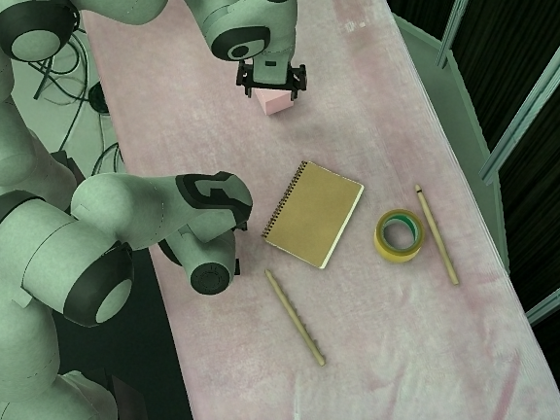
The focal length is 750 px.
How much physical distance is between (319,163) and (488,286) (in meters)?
0.454

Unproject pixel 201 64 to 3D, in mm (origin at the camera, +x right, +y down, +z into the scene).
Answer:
(-185, -344, 1787)

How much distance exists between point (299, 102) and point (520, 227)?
0.804m

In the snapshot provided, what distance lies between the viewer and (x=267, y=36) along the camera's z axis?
1359 millimetres

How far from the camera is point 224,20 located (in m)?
1.330

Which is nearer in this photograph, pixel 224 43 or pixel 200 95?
pixel 224 43

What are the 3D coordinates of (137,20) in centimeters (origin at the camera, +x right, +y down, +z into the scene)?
(-22.3, -29.6, 118.4)

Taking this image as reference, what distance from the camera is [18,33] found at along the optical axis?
3.426 ft

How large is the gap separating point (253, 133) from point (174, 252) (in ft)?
1.569

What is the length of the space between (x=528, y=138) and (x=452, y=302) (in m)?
0.696

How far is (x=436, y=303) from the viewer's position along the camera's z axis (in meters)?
1.580

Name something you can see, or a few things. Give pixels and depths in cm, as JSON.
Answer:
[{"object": "brown spiral notebook", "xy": [309, 208], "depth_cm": 164.6}, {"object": "wooden drumstick", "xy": [302, 332], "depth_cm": 154.9}, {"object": "yellow tape roll", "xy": [406, 255], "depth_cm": 156.9}]

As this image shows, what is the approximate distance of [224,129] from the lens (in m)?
1.727

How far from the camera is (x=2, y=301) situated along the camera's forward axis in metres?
0.953

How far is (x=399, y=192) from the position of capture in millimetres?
1668

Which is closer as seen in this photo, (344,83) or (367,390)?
(367,390)

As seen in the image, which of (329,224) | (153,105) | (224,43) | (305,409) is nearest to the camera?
(224,43)

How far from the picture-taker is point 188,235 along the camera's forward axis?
4.309 ft
